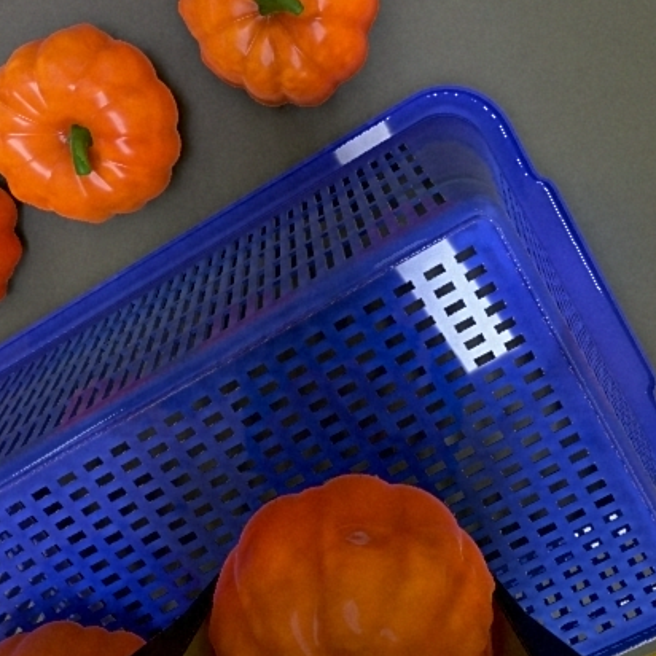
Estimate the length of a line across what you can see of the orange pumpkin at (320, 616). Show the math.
True size: about 7.6 cm
Edges: (211, 616), (493, 616)
Size in pixels = 493 - 211 = 282 px
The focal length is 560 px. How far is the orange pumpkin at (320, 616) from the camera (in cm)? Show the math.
Depth = focal length * true size / size in pixels = 560 * 7.6 / 282 = 15.1 cm
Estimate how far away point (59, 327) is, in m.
0.29
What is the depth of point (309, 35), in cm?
21.7
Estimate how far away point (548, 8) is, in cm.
25.9
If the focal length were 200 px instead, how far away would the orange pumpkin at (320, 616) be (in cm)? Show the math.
Depth = focal length * true size / size in pixels = 200 * 7.6 / 282 = 5.4 cm
